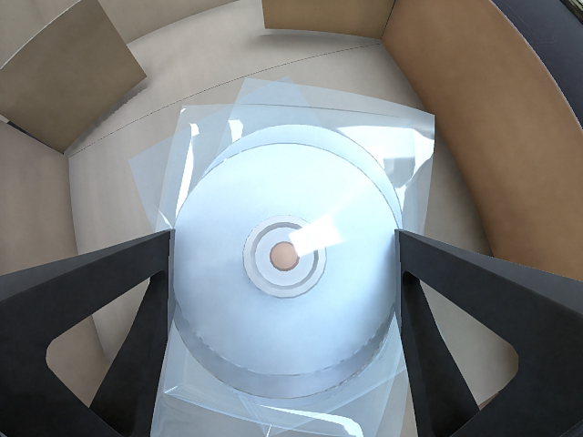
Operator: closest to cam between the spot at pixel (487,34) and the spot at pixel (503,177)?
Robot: spot at pixel (487,34)
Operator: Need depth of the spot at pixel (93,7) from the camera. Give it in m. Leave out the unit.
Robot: 0.076
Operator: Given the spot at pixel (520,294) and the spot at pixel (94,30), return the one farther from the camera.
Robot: spot at pixel (94,30)
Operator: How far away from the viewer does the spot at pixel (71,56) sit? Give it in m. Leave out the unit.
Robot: 0.087
